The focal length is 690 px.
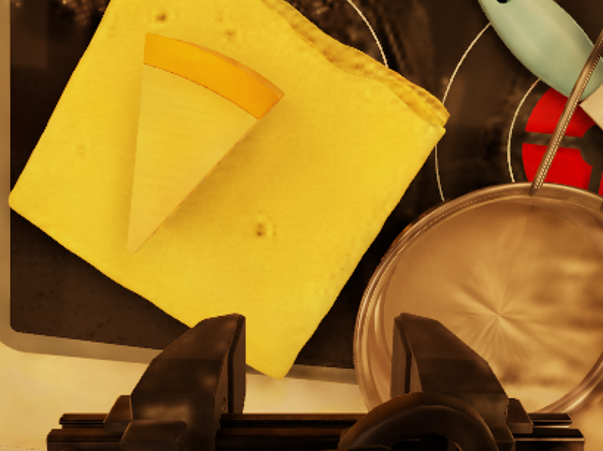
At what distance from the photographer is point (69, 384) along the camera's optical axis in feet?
0.802

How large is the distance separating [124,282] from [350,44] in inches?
4.07

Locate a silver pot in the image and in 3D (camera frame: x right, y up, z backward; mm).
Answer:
[478, 268], at (58, -14, -226)

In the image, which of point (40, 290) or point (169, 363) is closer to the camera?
point (169, 363)

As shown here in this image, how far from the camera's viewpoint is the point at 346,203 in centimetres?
21.4

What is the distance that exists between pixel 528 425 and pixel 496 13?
0.127 metres

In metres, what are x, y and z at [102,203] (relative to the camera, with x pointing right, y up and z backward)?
(-0.062, 0.007, -0.216)

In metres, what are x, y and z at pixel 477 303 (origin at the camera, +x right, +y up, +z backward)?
(0.059, -0.026, -0.228)

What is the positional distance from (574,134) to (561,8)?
3.9 cm

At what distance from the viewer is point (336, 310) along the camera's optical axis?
0.232 m

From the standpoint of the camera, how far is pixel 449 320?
0.230 metres

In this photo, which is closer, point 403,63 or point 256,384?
point 403,63

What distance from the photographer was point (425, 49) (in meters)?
0.213

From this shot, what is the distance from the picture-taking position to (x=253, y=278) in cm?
22.0

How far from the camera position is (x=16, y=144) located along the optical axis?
222 mm

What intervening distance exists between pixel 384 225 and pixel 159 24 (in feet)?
0.306

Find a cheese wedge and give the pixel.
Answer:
(175, 137)

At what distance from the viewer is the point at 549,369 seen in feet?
0.764

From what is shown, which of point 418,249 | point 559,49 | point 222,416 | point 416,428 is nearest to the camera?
point 416,428
